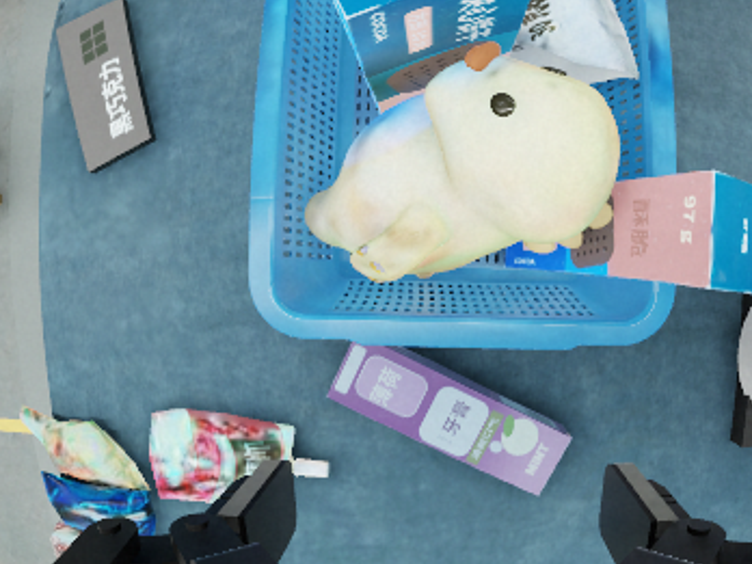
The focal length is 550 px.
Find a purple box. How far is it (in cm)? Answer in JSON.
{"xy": [489, 435], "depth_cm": 41.3}
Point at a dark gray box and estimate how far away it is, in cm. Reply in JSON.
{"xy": [100, 91], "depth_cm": 38.1}
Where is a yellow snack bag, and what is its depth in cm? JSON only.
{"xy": [65, 446], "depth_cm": 41.3}
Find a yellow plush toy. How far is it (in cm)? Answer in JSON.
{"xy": [552, 178], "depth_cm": 24.3}
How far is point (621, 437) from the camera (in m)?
0.453
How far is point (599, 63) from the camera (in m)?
0.308
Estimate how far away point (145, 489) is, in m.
0.446
